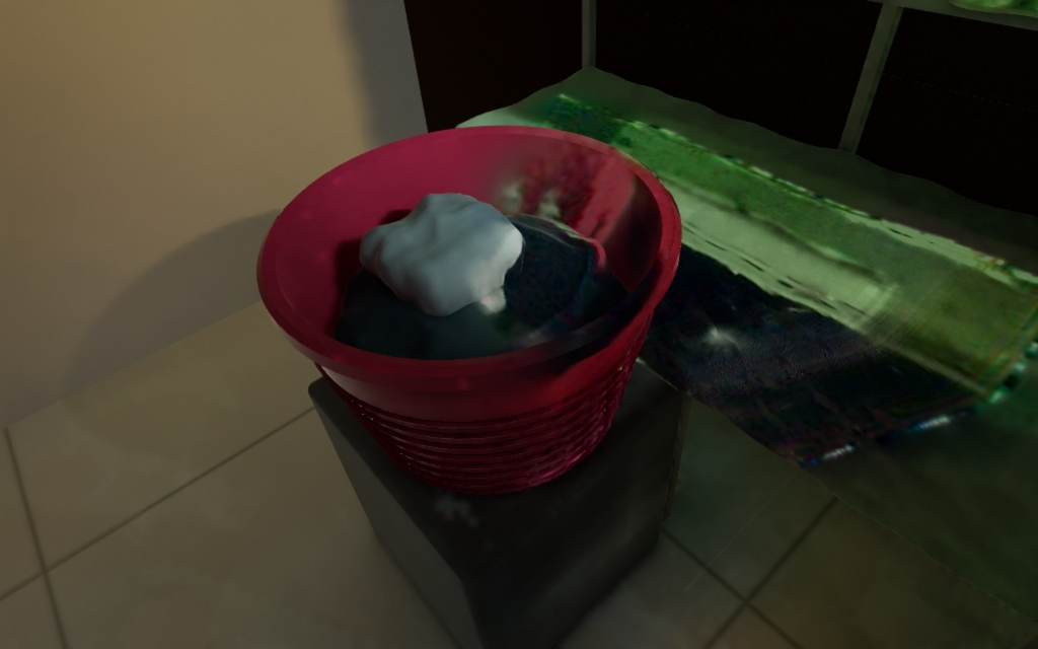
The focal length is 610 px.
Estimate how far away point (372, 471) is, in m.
0.57
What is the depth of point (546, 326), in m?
0.47
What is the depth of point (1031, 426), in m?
0.37
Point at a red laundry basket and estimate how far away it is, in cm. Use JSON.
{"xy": [453, 404], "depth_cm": 40.2}
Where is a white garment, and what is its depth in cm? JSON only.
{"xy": [438, 272], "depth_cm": 45.7}
